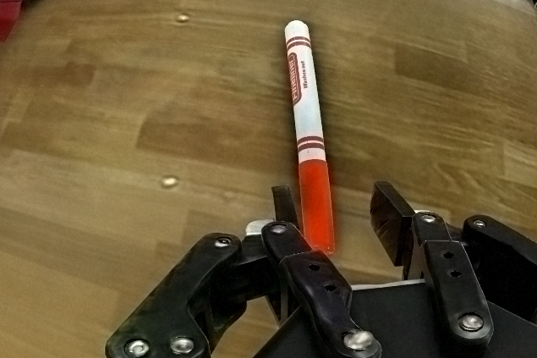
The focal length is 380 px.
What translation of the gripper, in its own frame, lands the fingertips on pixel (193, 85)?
left: 67 mm, up: 41 mm, forward: 70 mm
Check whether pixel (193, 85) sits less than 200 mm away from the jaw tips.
yes
